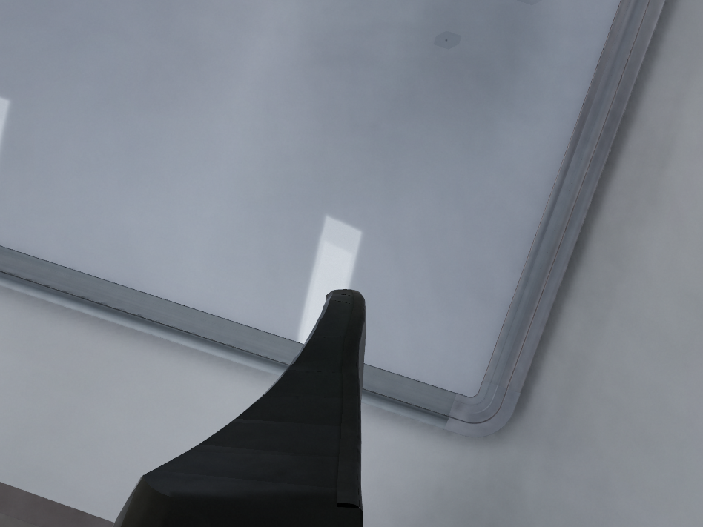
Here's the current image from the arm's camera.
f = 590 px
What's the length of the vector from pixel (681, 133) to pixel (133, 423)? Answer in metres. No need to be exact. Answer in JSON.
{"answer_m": 0.28}
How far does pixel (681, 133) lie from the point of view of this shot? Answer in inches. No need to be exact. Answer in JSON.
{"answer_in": 11}
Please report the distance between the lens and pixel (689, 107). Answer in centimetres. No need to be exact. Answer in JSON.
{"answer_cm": 27}
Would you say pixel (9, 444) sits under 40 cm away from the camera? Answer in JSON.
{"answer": true}
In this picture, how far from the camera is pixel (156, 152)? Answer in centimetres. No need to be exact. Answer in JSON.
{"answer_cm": 25}
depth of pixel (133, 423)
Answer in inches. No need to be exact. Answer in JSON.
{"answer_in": 11}
